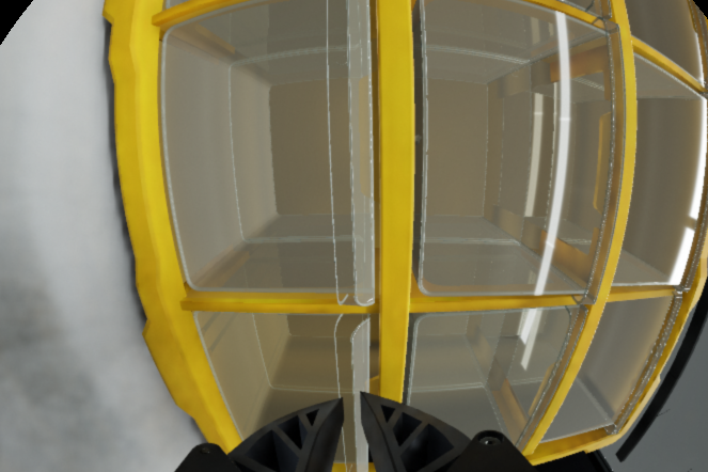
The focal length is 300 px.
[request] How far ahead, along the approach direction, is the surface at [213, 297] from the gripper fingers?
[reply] 0.5 centimetres
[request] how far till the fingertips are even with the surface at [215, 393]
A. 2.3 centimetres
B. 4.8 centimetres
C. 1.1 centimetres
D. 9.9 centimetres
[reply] A.
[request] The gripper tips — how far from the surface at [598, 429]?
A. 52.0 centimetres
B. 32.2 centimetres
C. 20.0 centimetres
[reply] C.
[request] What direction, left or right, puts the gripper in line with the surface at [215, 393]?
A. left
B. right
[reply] A.
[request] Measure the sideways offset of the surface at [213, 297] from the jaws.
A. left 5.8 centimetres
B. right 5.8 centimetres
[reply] A.
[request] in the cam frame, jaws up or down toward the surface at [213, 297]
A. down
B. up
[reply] B.
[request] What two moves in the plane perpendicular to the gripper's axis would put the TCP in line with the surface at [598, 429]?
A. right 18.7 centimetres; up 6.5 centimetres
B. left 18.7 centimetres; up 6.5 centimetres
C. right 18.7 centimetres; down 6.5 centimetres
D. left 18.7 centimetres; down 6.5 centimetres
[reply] C.
